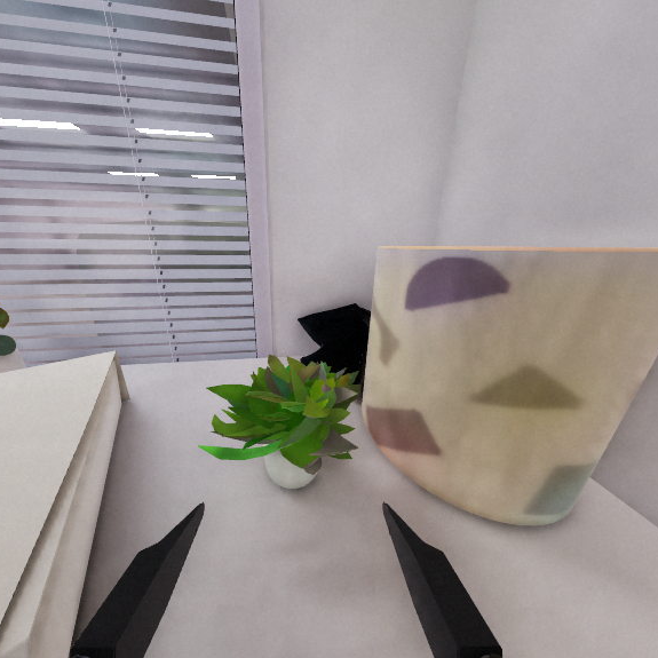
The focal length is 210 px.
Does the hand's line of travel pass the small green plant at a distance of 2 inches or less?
Yes
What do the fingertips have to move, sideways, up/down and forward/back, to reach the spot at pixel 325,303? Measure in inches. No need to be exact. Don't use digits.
Two inches to the right; five inches up; nine inches forward
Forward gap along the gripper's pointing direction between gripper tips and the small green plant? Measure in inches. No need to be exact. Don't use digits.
One inch
